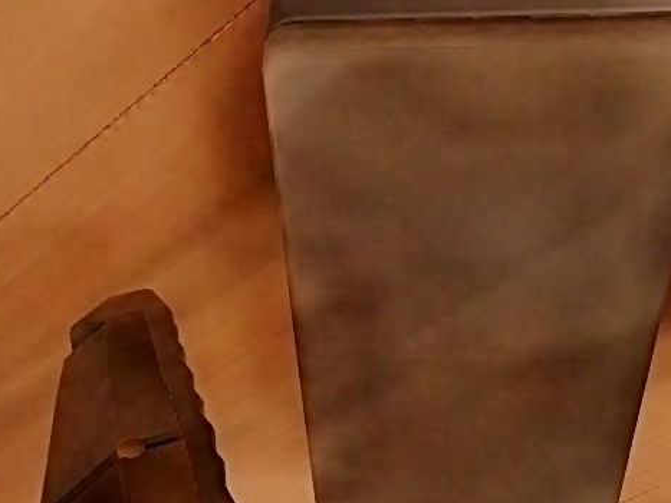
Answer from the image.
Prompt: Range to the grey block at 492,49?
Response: 123mm

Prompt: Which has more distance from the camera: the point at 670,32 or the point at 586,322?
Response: The point at 586,322

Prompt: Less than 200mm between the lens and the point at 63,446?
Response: Yep

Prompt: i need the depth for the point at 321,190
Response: 138mm

